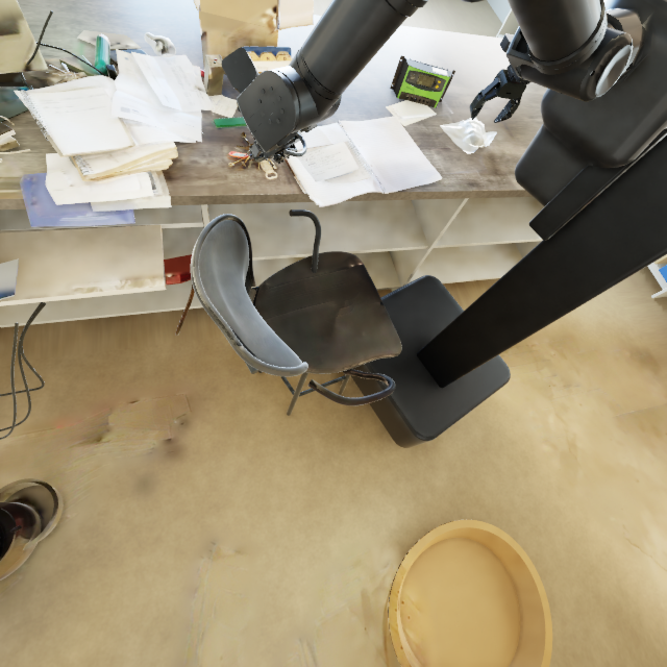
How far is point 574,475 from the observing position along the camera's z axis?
1820 millimetres

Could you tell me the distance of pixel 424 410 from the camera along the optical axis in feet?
4.804

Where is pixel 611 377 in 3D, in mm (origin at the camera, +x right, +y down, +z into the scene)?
(1611, 257, 2127)

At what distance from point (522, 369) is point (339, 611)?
147.3cm

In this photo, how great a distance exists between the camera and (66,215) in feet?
2.710

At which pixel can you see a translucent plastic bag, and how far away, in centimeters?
(466, 132), 124.9 centimeters

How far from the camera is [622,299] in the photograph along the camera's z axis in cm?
242.3

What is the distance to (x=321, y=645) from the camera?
1329 mm

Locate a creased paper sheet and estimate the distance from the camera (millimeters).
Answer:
(179, 70), 1066 millimeters

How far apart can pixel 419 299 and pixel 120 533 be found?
1513 millimetres

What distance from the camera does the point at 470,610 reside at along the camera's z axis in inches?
57.82

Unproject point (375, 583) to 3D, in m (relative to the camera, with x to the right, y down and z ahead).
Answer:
(0.167, 0.985, 1.447)

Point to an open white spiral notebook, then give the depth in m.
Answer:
[396,173], 1.105 m

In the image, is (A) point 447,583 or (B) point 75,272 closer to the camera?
(B) point 75,272

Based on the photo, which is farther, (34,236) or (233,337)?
(34,236)

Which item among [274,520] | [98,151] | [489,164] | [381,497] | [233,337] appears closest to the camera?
[233,337]

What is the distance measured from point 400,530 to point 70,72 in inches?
75.03

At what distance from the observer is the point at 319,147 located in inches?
41.81

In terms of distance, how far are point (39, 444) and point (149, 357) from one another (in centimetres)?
49.7

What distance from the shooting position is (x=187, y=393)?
1.598 meters

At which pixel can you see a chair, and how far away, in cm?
[289,323], 109.7 cm
